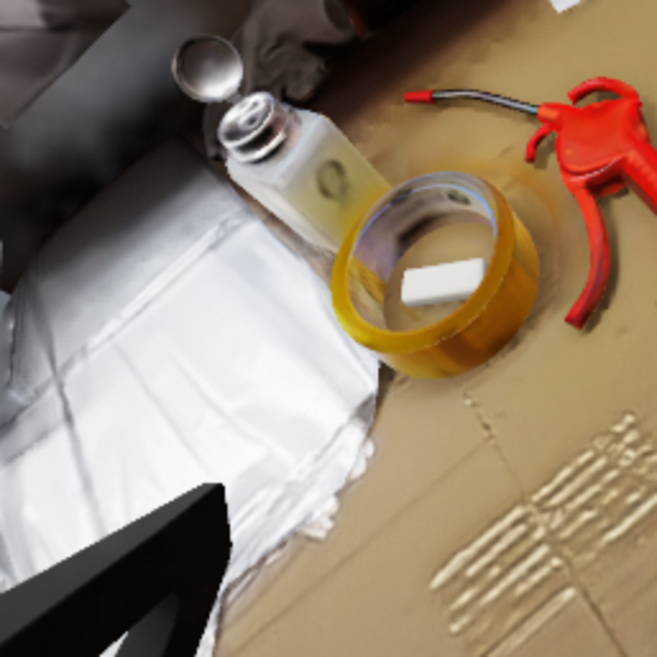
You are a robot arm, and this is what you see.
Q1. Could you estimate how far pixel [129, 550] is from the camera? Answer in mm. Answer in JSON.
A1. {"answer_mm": 94}

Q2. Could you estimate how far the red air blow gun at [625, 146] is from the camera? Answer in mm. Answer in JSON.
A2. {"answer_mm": 315}

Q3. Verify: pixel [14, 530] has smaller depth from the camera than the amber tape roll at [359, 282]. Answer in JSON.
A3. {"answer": false}

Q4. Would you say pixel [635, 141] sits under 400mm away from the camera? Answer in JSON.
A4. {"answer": true}

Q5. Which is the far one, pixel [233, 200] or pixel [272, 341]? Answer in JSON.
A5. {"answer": "pixel [233, 200]"}

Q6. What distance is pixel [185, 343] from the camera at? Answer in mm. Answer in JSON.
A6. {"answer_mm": 441}

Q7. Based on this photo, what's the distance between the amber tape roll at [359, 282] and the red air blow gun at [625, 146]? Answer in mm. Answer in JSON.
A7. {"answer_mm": 161}

